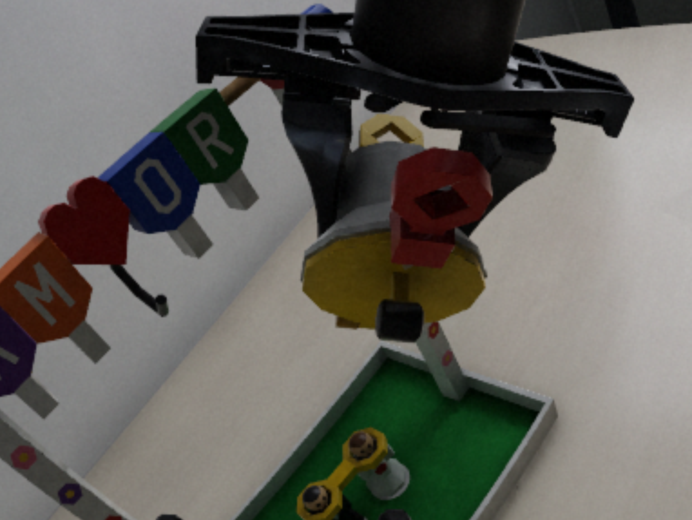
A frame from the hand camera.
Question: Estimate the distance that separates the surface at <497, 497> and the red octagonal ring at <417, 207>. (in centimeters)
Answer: 24.5

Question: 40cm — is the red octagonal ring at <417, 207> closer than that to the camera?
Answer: Yes

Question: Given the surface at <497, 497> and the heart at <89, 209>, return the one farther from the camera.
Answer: surface at <497, 497>

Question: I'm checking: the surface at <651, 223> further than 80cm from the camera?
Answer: No

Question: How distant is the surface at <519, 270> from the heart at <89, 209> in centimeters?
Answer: 38.4

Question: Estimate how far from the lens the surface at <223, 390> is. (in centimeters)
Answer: 56.0

